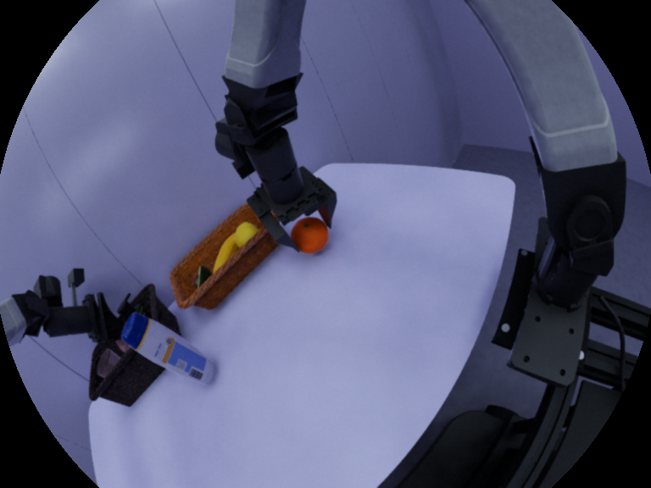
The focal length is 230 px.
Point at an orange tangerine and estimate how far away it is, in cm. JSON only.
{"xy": [312, 229], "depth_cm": 40.1}
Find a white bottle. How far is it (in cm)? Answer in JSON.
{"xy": [154, 343], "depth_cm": 22.4}
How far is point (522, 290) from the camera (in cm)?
17.8
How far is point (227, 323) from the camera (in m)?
0.385
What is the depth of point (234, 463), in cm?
18.4
